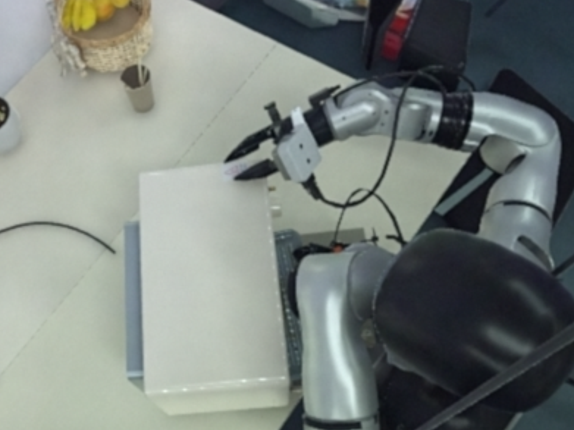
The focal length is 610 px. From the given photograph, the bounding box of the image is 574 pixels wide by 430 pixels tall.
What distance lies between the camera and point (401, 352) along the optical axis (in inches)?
17.94

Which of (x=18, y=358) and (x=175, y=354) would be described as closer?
(x=175, y=354)

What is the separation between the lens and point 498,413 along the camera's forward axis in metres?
0.551

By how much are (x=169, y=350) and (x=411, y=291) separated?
367 millimetres

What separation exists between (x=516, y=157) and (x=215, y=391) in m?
0.436

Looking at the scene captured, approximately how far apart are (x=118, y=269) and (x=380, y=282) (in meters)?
0.592

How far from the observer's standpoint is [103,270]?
3.115ft

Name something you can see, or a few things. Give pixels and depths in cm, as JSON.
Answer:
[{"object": "white toaster oven", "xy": [222, 317], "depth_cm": 72.9}, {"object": "wicker basket", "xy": [104, 47], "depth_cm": 102.4}]

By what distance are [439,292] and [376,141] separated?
646 millimetres

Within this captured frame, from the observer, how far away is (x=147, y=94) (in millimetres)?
1043

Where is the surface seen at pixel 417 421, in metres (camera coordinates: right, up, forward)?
(0.118, -0.190, 0.560)

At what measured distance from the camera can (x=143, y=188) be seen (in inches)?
31.86

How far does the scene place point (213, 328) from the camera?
2.373 ft

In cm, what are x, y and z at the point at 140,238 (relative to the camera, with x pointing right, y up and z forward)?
(-19.2, -3.1, 77.9)

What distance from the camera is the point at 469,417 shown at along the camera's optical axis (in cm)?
54.3

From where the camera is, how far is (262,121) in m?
1.074

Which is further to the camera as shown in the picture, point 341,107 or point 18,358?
point 18,358
